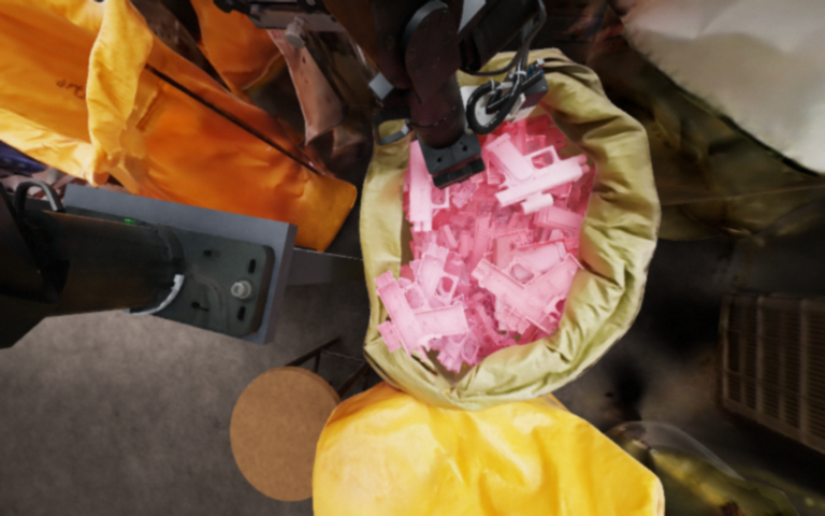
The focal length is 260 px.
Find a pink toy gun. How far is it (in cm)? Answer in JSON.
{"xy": [422, 210], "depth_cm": 40.9}
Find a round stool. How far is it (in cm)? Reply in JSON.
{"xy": [297, 421], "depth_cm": 60.8}
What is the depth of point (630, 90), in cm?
52.2
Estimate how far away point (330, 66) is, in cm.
52.2
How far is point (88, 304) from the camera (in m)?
0.154
